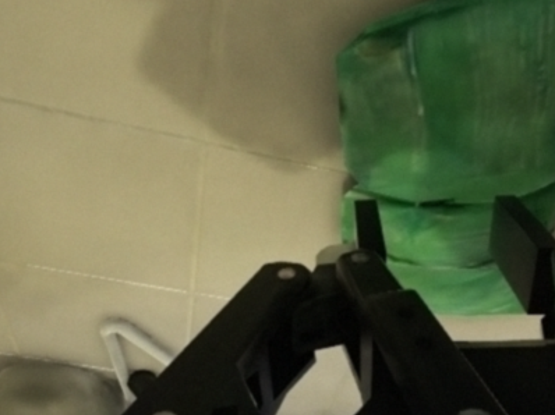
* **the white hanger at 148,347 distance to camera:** 12.5 inches
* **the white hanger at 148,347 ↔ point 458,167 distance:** 8.9 inches
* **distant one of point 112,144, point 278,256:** Point 278,256
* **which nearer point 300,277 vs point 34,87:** Point 300,277
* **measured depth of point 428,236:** 8.1 inches
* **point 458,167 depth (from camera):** 7.1 inches
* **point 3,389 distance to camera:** 13.3 inches
